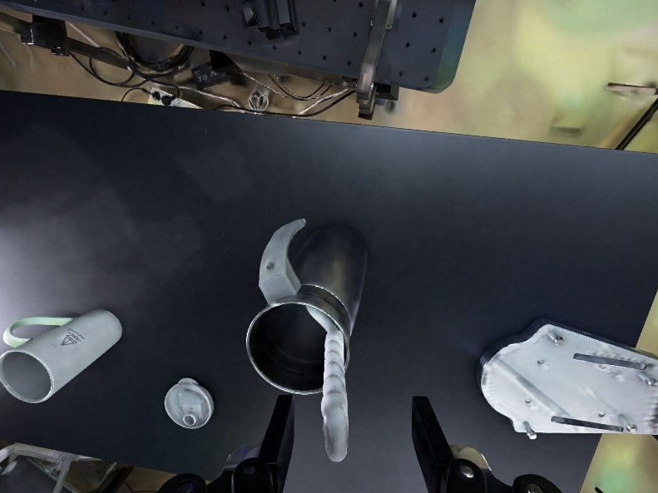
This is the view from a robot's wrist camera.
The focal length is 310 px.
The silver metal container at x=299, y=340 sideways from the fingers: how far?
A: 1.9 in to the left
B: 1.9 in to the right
A
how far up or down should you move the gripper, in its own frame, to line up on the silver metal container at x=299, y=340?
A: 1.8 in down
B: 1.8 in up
A
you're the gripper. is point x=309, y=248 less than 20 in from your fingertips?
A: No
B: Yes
B
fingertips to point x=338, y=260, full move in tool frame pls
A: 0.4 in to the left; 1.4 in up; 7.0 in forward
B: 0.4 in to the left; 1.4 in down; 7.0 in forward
A
